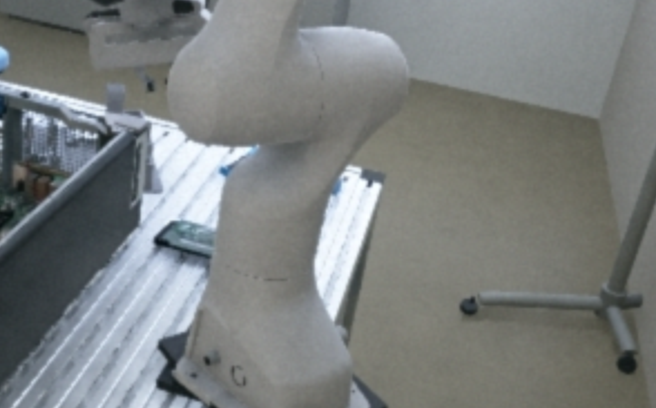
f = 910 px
1. Camera-to-green graphics card @ [186, 241] range?
49 inches.
2. distance camera the spot at pixel [81, 360]
40 inches.
3. Compare the depth of the spot at pixel [322, 335] and the spot at pixel [175, 30]; which is closer to the camera?
The spot at pixel [322, 335].
4. Along the viewing direction, how far away is the spot at pixel [168, 59]?
54 inches.
5. Estimate how far the spot at pixel [175, 30] lies from the green graphics card @ [186, 241] in the physical scene.
13 inches.
6. So how far away from us is the spot at pixel [121, 326] in this picture?
43 inches.
